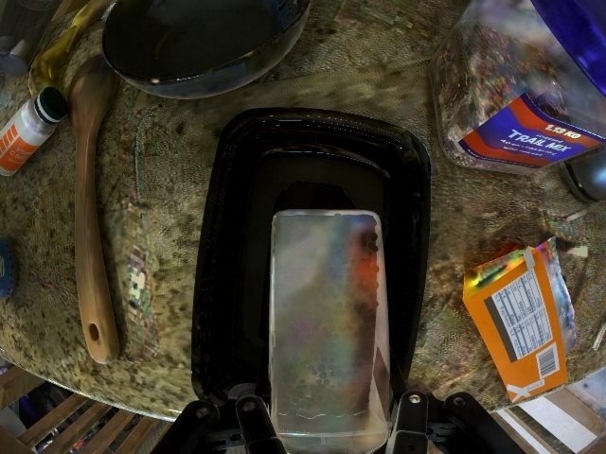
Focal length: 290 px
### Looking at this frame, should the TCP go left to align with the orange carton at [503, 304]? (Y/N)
N

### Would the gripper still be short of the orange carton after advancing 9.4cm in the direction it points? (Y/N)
N

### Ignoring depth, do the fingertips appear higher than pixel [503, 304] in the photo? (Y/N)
N

